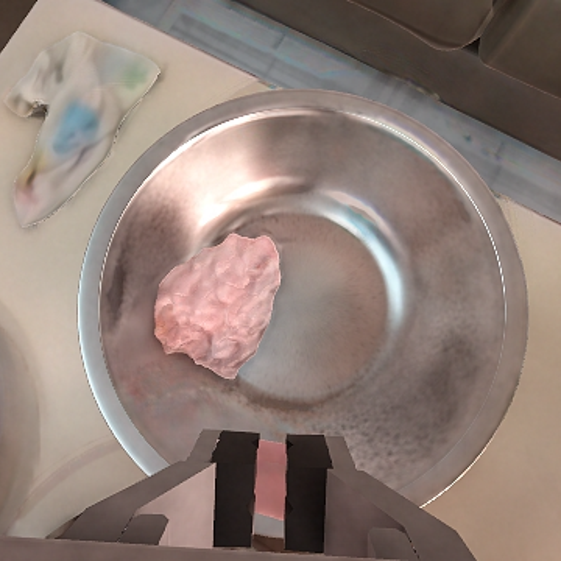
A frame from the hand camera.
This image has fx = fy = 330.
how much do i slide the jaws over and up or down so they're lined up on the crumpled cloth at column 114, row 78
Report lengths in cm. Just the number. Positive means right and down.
(-15.4, -23.3)
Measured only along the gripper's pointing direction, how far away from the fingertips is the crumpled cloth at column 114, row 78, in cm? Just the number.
22.0
